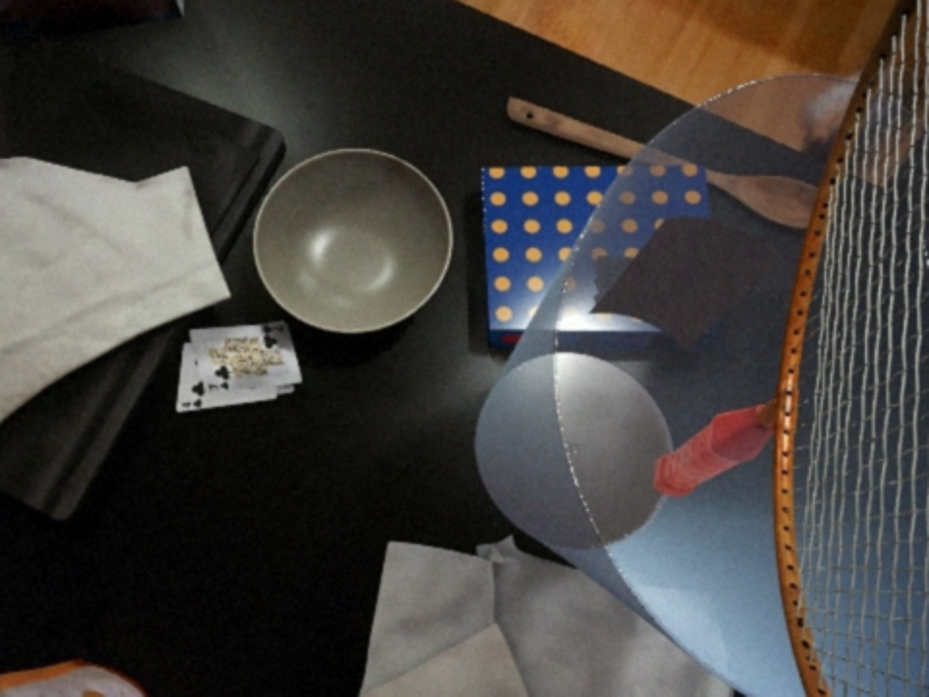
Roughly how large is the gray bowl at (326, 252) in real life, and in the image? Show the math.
Actual size ~ 16.8 cm
Opposite edges: (253, 242), (452, 242)
Size in pixels = 452 - 253 = 199 px
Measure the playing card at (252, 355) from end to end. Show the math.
Actual size ~ 8.3 cm
Opposite edges: (197, 361), (293, 351)
Size in pixels = sqrt((293 - 197)**2 + (361 - 351)**2) = 97 px
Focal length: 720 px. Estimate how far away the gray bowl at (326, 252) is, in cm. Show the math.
Distance = focal length * actual size / size in pixels = 720 * 16.8 / 199 = 60.8 cm
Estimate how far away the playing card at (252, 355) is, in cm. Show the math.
Distance = focal length * actual size / size in pixels = 720 * 8.3 / 97 = 61.6 cm
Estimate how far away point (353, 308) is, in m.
0.627
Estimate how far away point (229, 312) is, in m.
0.646
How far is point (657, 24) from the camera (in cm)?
160.9
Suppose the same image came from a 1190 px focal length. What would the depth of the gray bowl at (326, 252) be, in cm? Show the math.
Distance = focal length * actual size / size in pixels = 1190 * 16.8 / 199 = 100.5 cm
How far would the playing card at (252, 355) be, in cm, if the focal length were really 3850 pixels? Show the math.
Distance = focal length * actual size / size in pixels = 3850 * 8.3 / 97 = 329.4 cm
